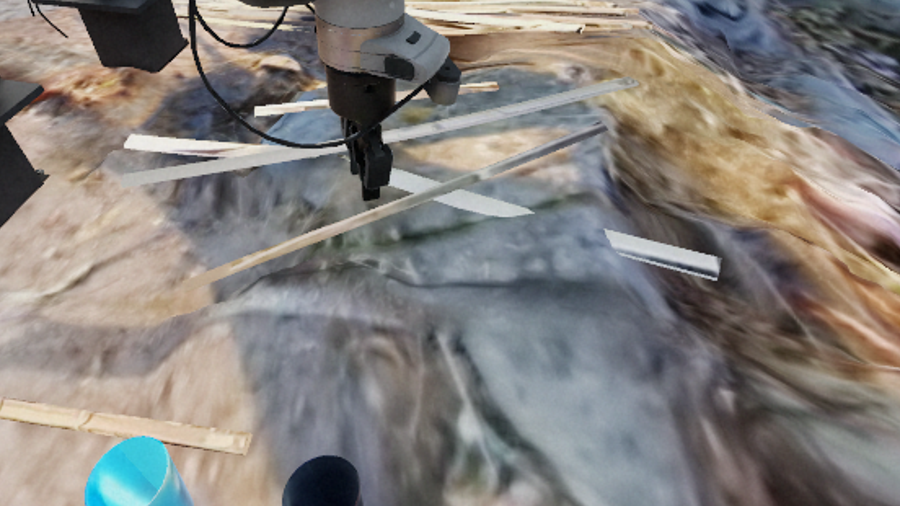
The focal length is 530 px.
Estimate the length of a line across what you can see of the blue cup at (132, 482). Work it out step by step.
Physical span ≈ 10.5 cm
Edges: (94, 468), (193, 505)
Apparent span = √((193 − 94)² + (505 − 468)²) = 106 px
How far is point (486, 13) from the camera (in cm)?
120.2
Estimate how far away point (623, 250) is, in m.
0.642
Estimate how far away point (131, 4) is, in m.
1.004
